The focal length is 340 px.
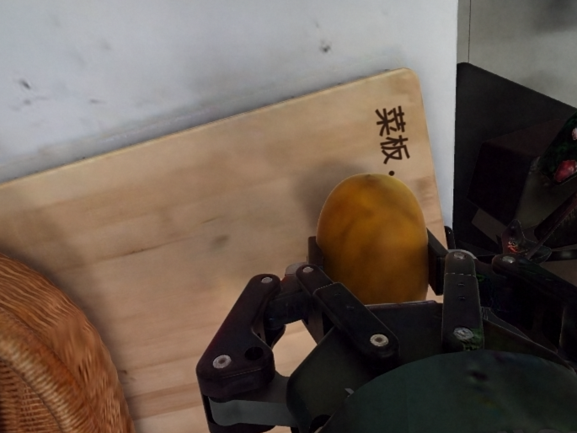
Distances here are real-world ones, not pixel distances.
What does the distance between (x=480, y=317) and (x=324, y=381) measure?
54 millimetres

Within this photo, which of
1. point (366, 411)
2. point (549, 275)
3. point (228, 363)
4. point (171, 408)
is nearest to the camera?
point (366, 411)

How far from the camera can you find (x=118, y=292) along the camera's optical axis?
0.267m

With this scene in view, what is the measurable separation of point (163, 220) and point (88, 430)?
0.132 metres

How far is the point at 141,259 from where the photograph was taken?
0.256 m

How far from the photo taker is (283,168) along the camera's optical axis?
227 mm

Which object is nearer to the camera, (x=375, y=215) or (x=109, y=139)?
(x=375, y=215)

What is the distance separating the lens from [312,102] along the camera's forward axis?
0.211 metres

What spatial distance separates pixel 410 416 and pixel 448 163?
213mm

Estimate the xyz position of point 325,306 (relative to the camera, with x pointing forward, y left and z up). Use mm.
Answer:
(128, -14, -32)

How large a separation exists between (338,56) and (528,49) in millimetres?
716

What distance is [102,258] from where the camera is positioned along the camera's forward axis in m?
0.257

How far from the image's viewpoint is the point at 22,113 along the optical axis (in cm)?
24.2

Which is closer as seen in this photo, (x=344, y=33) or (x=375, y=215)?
(x=375, y=215)

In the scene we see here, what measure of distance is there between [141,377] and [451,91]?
1.061 feet

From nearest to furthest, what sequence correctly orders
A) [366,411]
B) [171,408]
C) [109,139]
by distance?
[366,411]
[109,139]
[171,408]

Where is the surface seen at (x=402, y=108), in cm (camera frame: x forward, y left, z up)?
(20.9, -7.2, 6.9)

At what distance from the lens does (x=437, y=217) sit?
0.235m

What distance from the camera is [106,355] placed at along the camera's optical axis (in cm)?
26.2

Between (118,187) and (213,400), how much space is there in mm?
174

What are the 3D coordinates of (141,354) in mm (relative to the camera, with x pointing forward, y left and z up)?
(287, 116, -108)

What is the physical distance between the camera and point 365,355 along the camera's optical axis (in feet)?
0.345

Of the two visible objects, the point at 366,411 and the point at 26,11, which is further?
the point at 26,11
